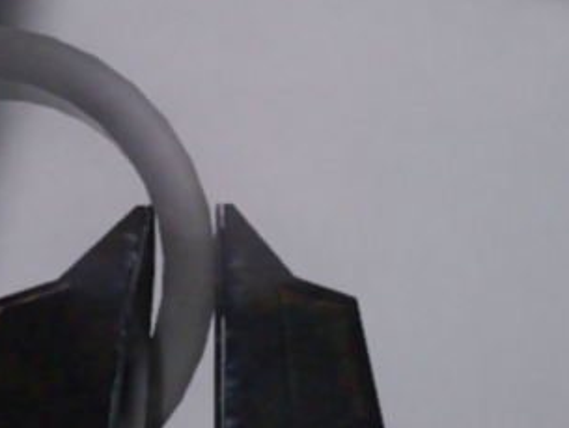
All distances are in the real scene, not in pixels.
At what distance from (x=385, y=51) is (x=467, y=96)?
0.053 feet

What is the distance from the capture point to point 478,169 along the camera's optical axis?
211mm

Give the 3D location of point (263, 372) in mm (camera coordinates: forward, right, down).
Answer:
(91, -2, 12)

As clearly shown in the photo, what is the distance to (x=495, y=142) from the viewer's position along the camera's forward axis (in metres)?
0.211

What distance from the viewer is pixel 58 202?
206 mm

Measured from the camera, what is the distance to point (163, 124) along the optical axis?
0.418 feet

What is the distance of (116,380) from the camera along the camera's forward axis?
9.0cm

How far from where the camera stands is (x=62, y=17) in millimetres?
208

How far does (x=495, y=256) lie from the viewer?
8.26 inches

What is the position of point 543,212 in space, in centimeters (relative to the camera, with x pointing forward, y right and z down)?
(21.1, 4.5, 0.0)

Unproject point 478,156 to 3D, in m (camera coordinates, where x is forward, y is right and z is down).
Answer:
(0.211, 0.034, -0.010)

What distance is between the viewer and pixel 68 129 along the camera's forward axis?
8.13 inches

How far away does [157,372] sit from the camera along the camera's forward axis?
0.412 ft
